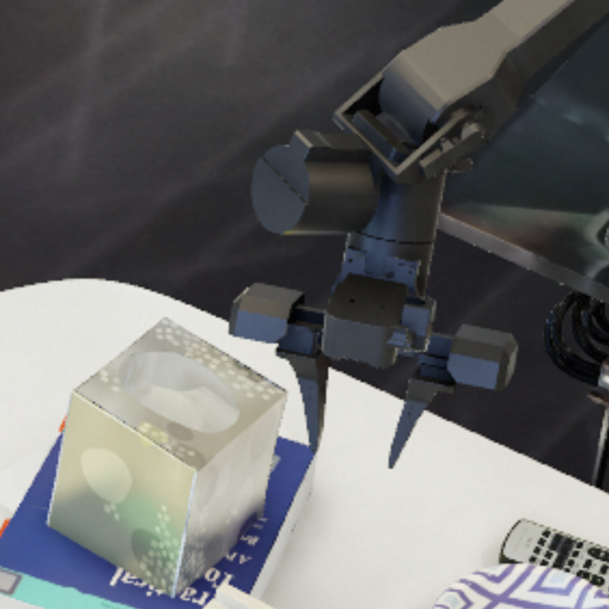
Between the point at (456, 37) and the tissue box at (195, 417), how far is it?
approx 0.34 m
From the camera, how far is the tissue box at (195, 417)?
About 2.17 m.
Distance from camera: which is greater, the point at (251, 303) or the point at (119, 344)?
I think the point at (119, 344).
Which is at a greater distance from the camera, the point at (508, 489) or the point at (456, 37)?
The point at (508, 489), by depth.
In this image, which is closer: the point at (227, 113) or the point at (394, 299)?
I'd say the point at (394, 299).
What's the camera depth reading for the point at (348, 288)?
2.04 m.
The point at (251, 303) and the point at (508, 489): distance?
Looks like 0.41 m.
